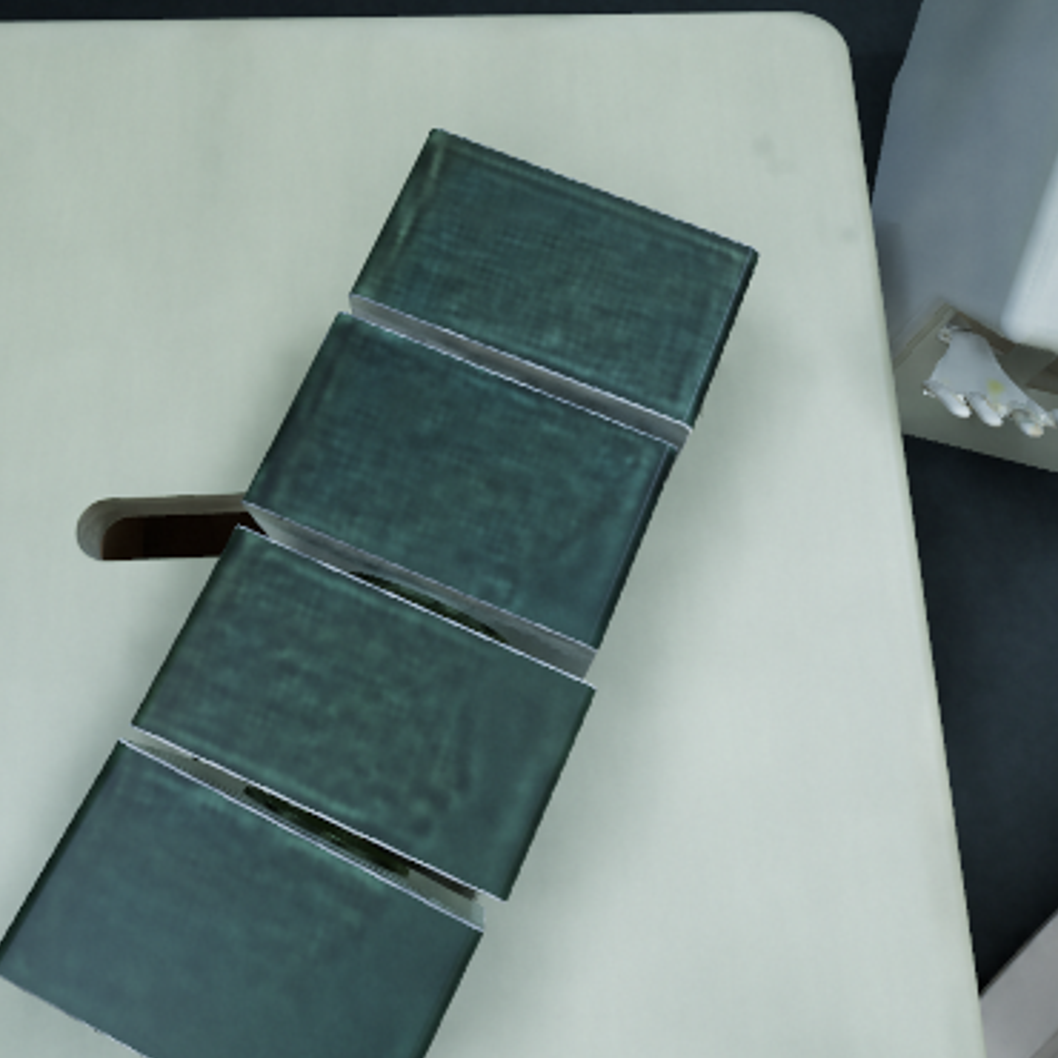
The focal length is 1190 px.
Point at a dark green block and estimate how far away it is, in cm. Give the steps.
Location: (416, 719)
Endpoints: (183, 625), (551, 795)
Span in the image = √((551 - 183)² + (795 - 625)²) = 405 px
Actual span ≈ 3.6 cm
Depth = focal length × actual span / span in the image = 1190 × 3.6 / 405 = 10.6 cm
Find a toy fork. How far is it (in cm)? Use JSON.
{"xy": [962, 370], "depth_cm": 19.6}
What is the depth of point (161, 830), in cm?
10.1
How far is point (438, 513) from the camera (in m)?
0.110
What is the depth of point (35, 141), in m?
0.161
